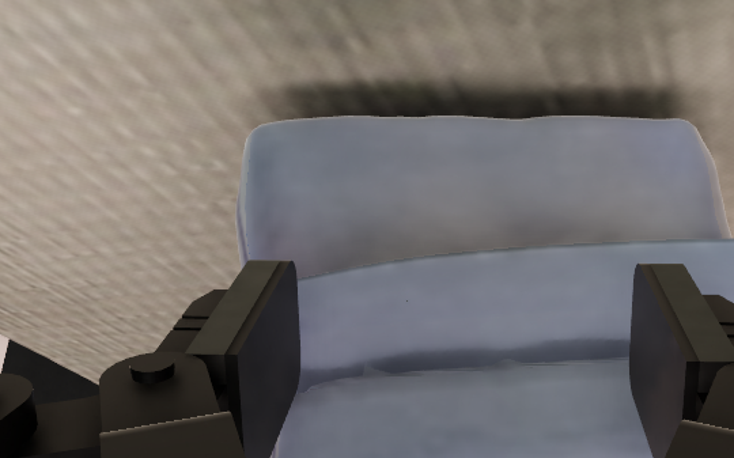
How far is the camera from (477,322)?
18.9 centimetres

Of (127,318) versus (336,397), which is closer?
(336,397)

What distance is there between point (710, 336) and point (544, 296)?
6.8cm

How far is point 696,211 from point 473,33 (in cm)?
6.0

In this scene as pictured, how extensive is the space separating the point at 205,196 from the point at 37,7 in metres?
0.086

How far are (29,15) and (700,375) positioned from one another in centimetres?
16.2

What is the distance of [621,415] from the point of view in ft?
0.584

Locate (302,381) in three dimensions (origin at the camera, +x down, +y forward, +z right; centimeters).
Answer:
(2.9, 19.0, -1.2)

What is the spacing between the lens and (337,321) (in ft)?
0.612

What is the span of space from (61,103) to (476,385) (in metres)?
0.129

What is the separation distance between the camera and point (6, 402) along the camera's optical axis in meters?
0.110

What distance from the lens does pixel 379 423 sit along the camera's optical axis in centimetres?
18.0

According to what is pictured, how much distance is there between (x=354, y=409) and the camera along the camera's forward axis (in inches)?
7.16

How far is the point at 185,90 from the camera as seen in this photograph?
0.775ft

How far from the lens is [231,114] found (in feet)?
0.803

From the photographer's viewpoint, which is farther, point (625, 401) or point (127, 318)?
point (127, 318)

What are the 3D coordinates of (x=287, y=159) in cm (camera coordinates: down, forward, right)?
(-1.5, 21.2, -1.7)

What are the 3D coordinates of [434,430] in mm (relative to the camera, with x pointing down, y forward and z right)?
(36, 179, 12)

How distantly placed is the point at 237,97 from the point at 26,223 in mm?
107

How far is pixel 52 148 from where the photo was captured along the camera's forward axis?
0.873 feet
